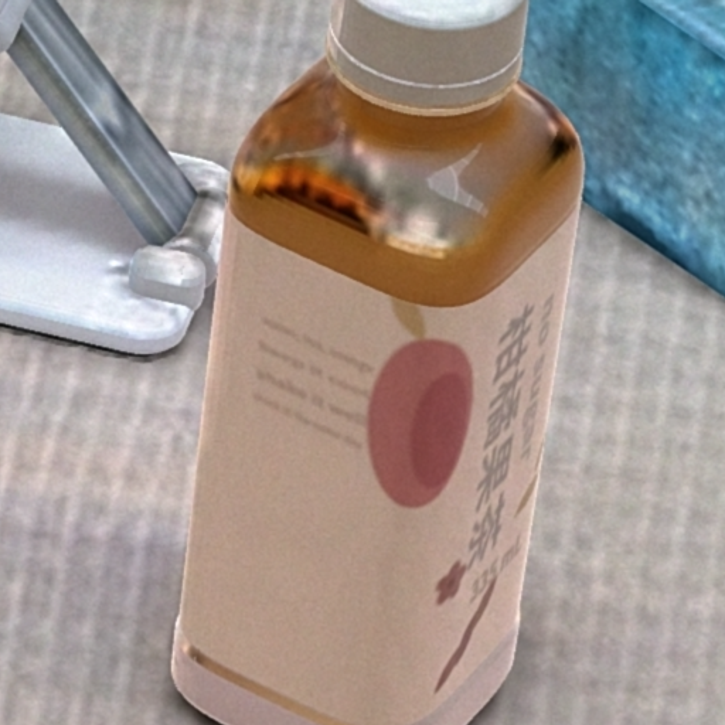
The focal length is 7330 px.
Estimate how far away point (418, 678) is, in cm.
149.3
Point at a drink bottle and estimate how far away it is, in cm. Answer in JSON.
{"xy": [456, 248], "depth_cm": 142.1}
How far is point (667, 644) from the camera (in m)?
1.557
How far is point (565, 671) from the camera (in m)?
1.548
